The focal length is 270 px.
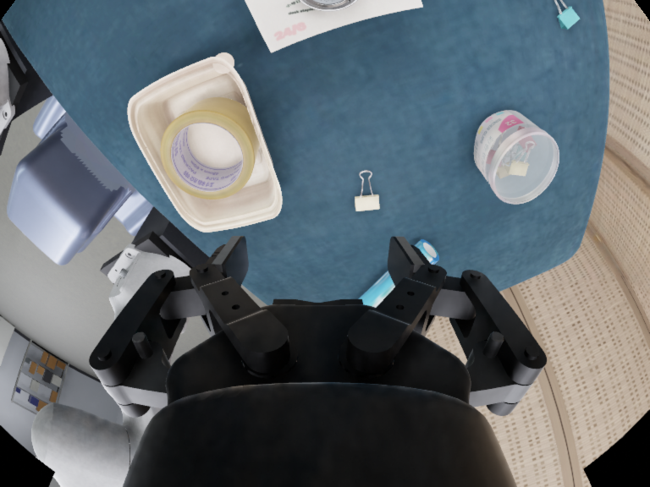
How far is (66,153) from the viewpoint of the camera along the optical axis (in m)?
0.321

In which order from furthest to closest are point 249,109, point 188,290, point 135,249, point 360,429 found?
point 135,249 > point 249,109 > point 188,290 > point 360,429

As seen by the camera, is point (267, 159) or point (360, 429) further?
point (267, 159)

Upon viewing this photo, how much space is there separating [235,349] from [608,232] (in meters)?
1.133

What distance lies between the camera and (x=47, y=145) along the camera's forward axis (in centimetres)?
28.1

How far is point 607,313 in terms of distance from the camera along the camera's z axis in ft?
1.738

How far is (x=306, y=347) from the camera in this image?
0.070 metres

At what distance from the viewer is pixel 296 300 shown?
9.2 cm

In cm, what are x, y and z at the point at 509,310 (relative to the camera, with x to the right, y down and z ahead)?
(6.6, 2.4, 8.0)

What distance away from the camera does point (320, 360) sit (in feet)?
0.216

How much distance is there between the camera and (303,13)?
0.487 ft

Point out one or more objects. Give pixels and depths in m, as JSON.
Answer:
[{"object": "cream binder clip", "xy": [359, 205], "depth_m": 0.345}, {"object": "clear plastic round container", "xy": [505, 122], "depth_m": 0.236}]

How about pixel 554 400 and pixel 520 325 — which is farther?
pixel 554 400

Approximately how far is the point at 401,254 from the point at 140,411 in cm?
12.8

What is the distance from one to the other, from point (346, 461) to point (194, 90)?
31.3 centimetres

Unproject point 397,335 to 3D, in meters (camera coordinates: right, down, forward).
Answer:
(0.018, 0.023, 0.063)

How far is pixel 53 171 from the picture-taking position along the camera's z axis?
11.51 inches

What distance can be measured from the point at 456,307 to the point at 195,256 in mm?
448
